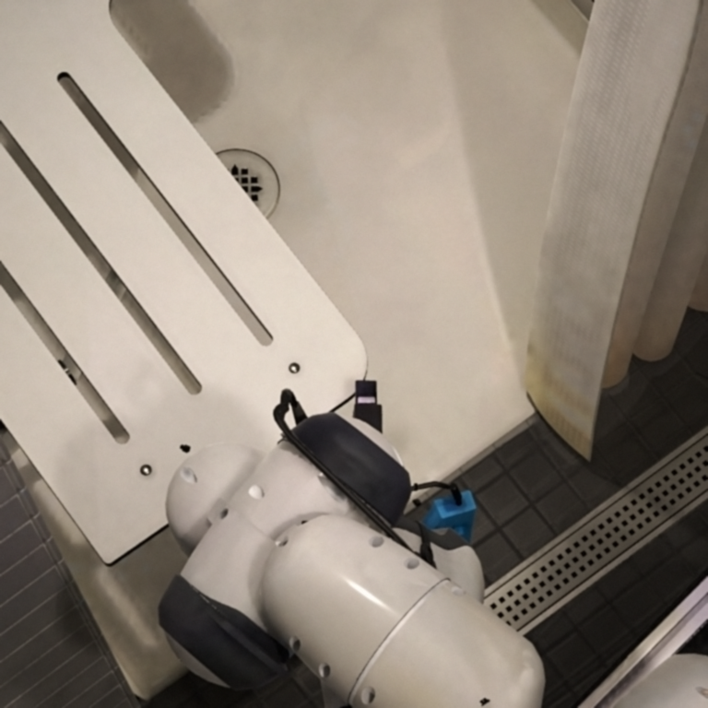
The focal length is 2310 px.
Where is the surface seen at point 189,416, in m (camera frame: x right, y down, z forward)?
(-0.166, 0.063, 2.322)

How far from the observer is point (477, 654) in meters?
1.527

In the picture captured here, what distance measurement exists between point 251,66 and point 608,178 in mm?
938

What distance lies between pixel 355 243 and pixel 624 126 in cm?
89.0

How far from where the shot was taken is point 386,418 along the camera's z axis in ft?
9.292

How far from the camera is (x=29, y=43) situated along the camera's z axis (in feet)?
8.095

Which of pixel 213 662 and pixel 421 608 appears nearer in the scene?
pixel 421 608

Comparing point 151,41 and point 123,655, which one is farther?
point 151,41

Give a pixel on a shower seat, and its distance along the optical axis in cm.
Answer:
[123, 514], 228.5 cm

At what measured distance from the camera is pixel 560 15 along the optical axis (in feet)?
9.730

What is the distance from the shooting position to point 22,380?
2.334 m

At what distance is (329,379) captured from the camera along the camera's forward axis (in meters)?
2.336

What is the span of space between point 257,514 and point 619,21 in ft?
1.888

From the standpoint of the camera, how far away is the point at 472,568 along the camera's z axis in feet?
6.664

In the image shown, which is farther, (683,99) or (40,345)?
(40,345)

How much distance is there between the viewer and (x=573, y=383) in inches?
102.85

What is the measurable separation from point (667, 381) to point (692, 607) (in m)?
0.930

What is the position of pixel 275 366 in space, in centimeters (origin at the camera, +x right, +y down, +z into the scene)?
(-8.0, 1.3, 234.1)
